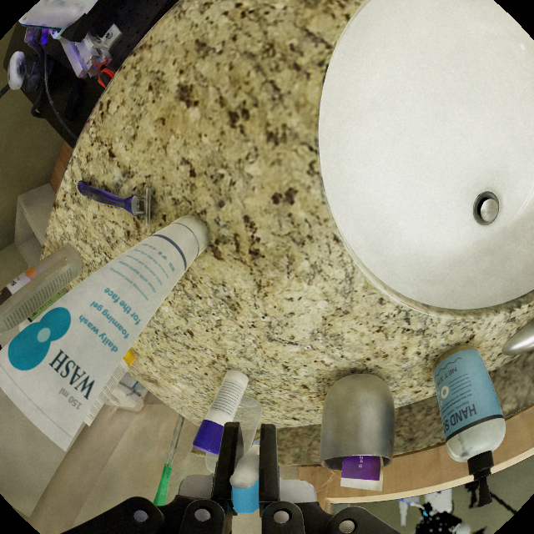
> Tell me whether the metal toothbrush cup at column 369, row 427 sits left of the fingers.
No
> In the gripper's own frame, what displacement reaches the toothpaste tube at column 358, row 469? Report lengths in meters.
The gripper should go 0.09 m right, 0.12 m down and 0.04 m forward.
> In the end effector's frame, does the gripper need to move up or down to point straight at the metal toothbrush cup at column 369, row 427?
In the end effector's frame, pointing straight at the metal toothbrush cup at column 369, row 427 requires the gripper to move down.
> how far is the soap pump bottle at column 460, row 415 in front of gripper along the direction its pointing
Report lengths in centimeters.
4 cm forward.
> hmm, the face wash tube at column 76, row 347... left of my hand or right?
The face wash tube at column 76, row 347? left.
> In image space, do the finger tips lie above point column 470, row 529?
Yes.
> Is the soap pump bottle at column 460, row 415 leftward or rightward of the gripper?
Looks like right.
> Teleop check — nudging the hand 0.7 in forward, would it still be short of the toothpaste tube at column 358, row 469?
Yes
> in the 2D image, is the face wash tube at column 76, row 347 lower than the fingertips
No.
